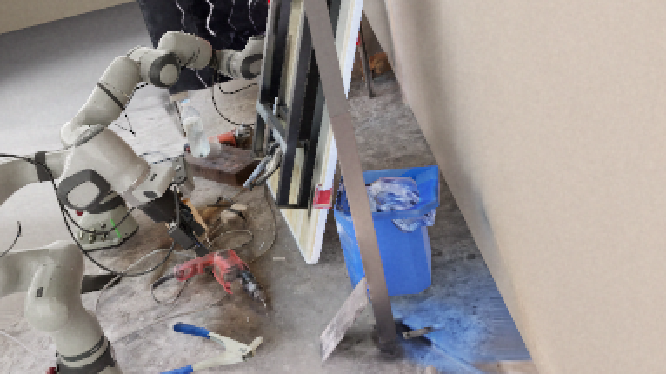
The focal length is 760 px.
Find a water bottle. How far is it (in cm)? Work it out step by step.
Pixel: (193, 124)
Endpoints: (187, 106), (202, 156)
Span in the image = sqrt((202 - 187)^2 + (156 - 106)^2) = 52 px
Actual span ≈ 19.7 cm
Depth = focal length * actual span / span in the image = 760 * 19.7 / 52 = 287.9 cm
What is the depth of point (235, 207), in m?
2.435
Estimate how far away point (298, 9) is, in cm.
227.5
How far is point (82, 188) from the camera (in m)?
1.492
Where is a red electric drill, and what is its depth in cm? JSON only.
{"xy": [240, 282], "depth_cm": 203.9}
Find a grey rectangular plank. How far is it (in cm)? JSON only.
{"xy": [339, 324], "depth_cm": 177.5}
